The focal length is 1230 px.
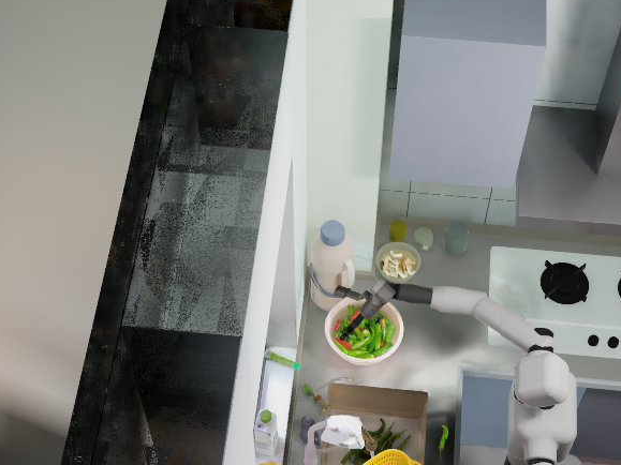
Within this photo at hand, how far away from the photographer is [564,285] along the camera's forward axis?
4630 mm

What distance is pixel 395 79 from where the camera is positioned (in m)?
4.096

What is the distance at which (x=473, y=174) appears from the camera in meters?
3.932

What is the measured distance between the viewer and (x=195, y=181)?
3.401 metres

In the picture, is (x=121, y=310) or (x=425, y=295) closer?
(x=121, y=310)

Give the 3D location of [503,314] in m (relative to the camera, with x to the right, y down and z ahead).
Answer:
(0.655, 0.278, 4.187)

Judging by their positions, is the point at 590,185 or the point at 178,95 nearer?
the point at 178,95

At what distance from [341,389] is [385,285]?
0.459m

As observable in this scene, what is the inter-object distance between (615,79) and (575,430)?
110.5 centimetres

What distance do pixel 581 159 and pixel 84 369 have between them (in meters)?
2.051

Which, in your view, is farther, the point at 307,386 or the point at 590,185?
the point at 307,386

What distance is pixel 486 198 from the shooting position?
461.7 centimetres

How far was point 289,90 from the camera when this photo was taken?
10.390 ft

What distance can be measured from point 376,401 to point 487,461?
0.607 metres

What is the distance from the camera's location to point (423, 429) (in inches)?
175.81

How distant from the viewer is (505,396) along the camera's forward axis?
15.256 ft

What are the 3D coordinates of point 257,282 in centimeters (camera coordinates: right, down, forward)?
(-11.9, 11.3, 279.3)
